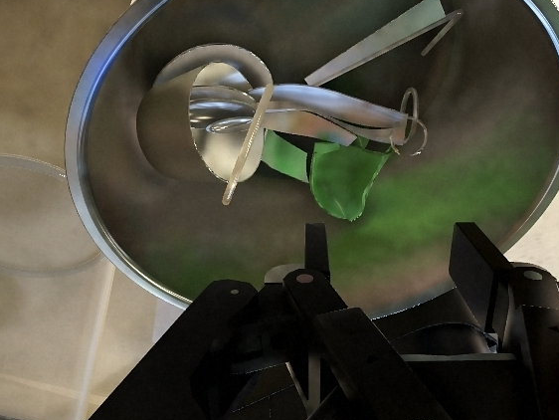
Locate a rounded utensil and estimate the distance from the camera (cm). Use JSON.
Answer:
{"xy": [167, 110], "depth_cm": 19.0}

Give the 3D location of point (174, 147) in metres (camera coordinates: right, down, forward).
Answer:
(-0.042, -0.025, 0.192)

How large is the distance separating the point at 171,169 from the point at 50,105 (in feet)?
0.29

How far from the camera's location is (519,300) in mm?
109

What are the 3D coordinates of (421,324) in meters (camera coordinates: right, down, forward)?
(0.081, 0.065, 0.258)

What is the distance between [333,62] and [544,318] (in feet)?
0.47

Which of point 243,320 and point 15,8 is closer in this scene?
point 243,320

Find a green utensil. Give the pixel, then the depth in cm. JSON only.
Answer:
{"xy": [352, 173], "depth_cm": 23.9}

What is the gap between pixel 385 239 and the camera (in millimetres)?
240

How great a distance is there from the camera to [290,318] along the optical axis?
11.9 centimetres

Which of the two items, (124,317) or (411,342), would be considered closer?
(411,342)

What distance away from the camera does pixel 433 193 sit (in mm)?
234

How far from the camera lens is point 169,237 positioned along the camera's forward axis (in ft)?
0.68

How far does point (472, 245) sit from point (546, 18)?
0.225 ft

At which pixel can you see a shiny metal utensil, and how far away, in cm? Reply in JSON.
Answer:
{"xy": [345, 106], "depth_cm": 21.6}

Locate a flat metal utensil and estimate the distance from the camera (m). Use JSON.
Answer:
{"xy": [387, 35], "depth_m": 0.192}

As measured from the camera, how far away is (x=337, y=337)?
93mm

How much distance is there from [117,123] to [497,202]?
161 mm

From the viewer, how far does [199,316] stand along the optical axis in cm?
10.9

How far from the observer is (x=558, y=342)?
0.09 meters

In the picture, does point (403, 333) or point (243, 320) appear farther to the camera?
point (403, 333)
